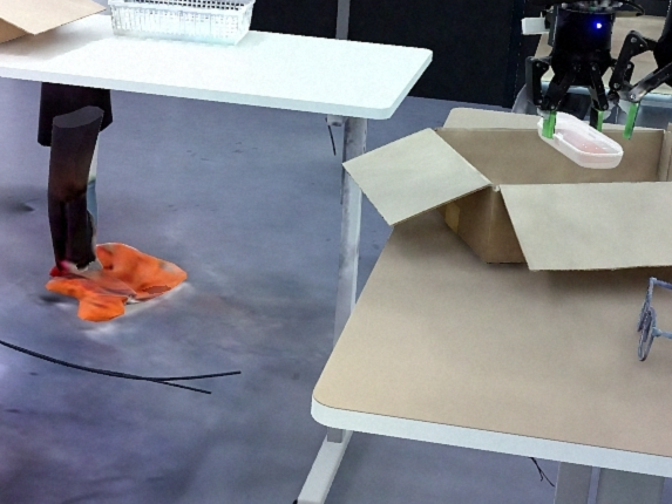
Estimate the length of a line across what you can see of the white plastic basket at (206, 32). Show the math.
True size ≈ 30.5 cm
Edge pixels: (110, 10), (250, 22)
Size in pixels = √((250 − 110)² + (22 − 10)²) = 141 px
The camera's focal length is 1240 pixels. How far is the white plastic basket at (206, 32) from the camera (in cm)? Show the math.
Distance = focal length × true size / size in pixels = 1240 × 30.5 / 141 = 268.2 cm
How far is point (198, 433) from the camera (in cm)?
284.6
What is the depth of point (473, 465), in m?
2.795
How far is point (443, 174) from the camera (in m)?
1.500
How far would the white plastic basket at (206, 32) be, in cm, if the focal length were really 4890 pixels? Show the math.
Distance = focal length × true size / size in pixels = 4890 × 30.5 / 141 = 1057.8 cm
